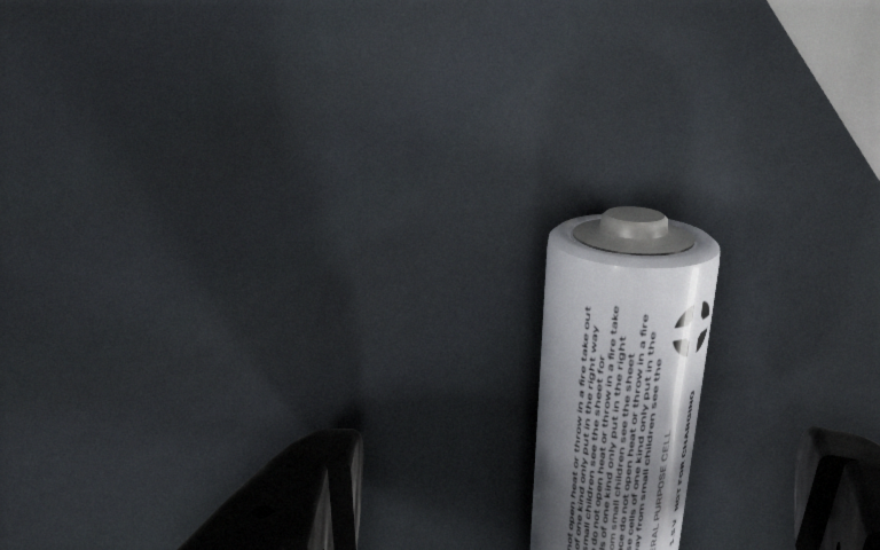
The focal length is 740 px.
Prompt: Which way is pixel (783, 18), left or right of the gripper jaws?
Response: Right

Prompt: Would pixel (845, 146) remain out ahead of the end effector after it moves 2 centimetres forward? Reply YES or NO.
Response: NO

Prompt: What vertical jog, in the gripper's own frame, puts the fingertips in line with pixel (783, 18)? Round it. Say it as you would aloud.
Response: Up: four centimetres

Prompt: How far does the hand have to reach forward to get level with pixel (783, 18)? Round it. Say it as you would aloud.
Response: One centimetre

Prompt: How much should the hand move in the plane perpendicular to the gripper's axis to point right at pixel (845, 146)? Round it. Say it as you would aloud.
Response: Right: three centimetres / up: three centimetres

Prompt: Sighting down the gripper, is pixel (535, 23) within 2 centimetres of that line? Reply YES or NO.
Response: NO

